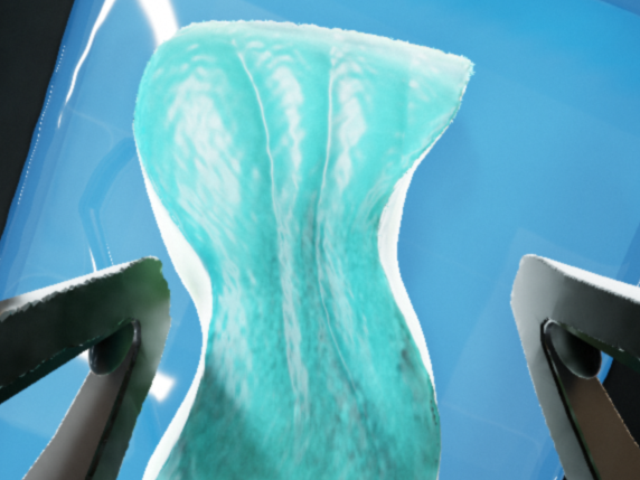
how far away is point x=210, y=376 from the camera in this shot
I'd estimate 8.3 centimetres.
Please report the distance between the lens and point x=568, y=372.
It's 7.2 centimetres away.
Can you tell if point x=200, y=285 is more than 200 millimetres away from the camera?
No.
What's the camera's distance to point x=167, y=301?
Its depth is about 9.0 centimetres.
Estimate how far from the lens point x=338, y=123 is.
I'd estimate 7.8 centimetres.
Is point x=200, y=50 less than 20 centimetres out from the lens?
Yes.
